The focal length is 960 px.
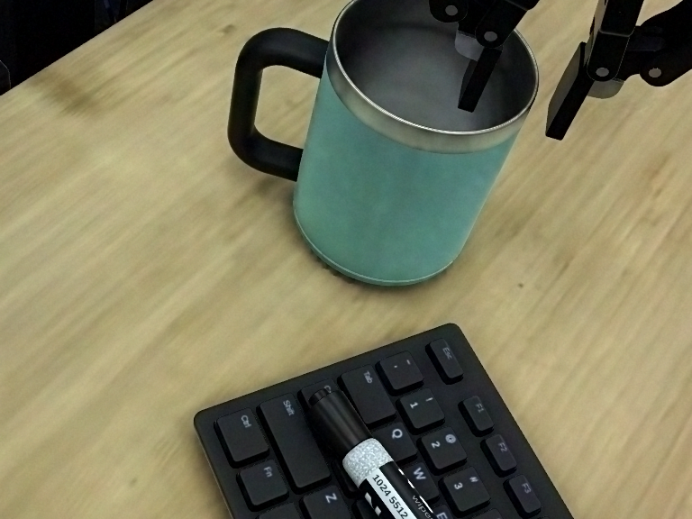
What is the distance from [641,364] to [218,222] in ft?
0.714

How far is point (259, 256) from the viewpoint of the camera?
462 millimetres

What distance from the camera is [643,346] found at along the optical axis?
1.559 ft

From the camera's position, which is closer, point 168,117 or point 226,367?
point 226,367

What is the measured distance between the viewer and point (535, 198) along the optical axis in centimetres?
51.9

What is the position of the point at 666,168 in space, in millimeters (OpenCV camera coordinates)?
(184, -53, 553)

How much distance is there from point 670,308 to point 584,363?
0.065m

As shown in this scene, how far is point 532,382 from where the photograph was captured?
45.0 cm

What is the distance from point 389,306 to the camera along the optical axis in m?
0.459

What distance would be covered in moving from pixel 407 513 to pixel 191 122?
0.244 meters

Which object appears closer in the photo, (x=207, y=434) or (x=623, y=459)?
(x=207, y=434)

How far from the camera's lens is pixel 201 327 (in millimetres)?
433

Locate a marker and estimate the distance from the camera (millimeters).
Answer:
(359, 464), 366 millimeters

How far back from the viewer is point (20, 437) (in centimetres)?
38.8

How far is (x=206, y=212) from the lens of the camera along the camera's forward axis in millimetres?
471

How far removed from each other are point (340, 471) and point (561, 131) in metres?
0.168

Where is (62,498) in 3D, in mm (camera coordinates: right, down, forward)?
(-111, 94, 377)

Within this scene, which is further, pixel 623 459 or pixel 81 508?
pixel 623 459
